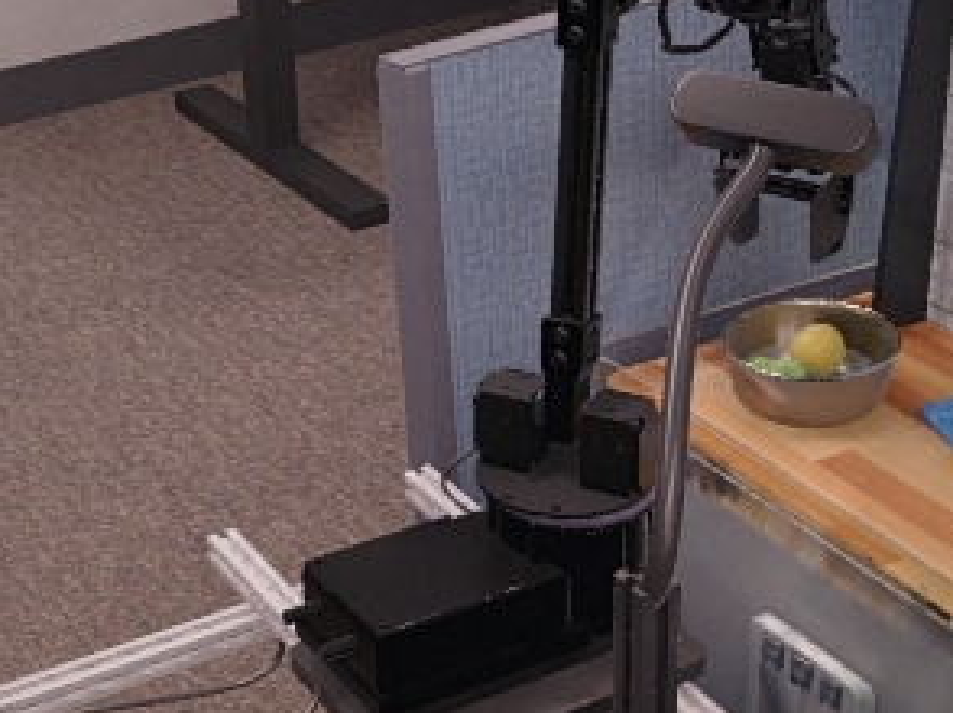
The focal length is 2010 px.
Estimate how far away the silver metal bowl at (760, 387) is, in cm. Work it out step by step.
Physical span ≈ 10.5 cm
Opposite edges: (729, 362), (894, 362)
Apparent span = 894 − 729 = 165 px
Distance from the camera = focal length × physical span ÷ apparent span = 2010 × 10.5 ÷ 165 = 127.9 cm
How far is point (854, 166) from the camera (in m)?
0.855
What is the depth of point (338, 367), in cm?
260.7
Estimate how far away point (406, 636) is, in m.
1.045
